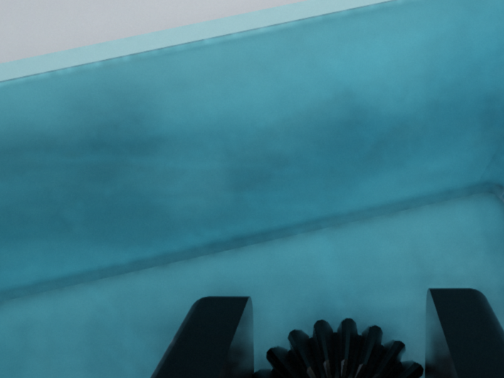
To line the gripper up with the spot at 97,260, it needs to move 4 cm left.
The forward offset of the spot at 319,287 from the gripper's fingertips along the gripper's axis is 4 cm.
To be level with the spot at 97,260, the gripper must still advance 3 cm.
